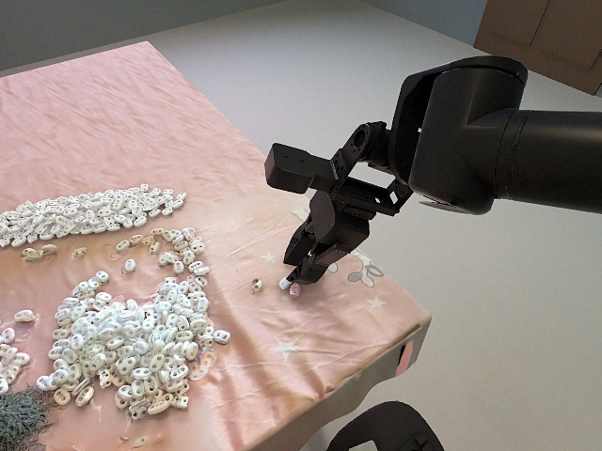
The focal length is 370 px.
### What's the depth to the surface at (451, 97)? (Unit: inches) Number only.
12.6

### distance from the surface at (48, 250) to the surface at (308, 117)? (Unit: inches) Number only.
70.1

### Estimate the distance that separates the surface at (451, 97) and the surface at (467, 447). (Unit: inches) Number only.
42.5

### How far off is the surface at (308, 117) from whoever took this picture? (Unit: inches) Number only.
86.3

